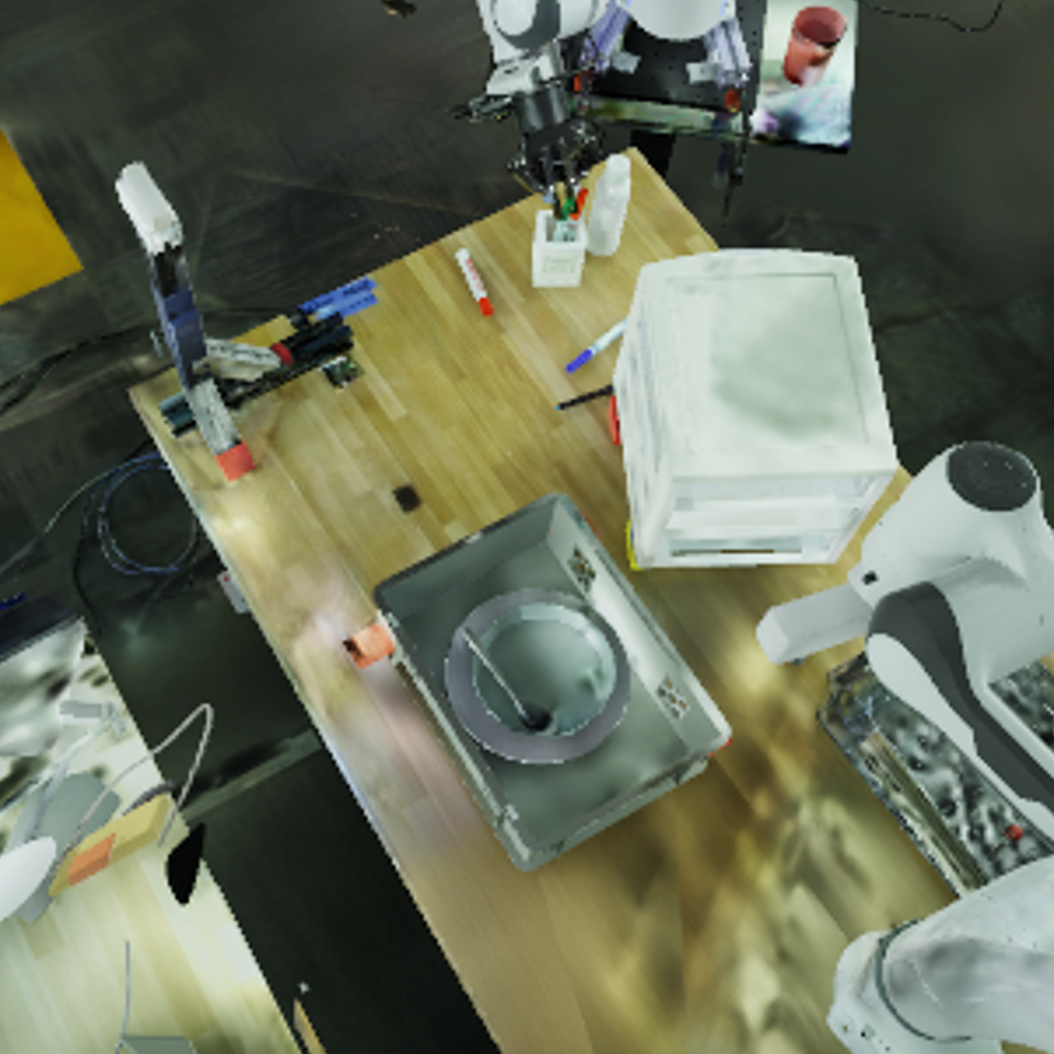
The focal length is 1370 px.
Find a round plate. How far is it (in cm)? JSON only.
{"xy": [537, 747], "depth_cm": 179.2}
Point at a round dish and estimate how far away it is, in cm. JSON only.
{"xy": [548, 656], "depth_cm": 184.3}
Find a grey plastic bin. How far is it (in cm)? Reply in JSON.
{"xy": [621, 765], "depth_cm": 178.6}
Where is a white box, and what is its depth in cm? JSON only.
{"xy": [565, 271], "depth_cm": 206.3}
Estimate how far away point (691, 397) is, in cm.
166.5
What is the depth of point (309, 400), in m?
2.019
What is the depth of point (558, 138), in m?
1.926
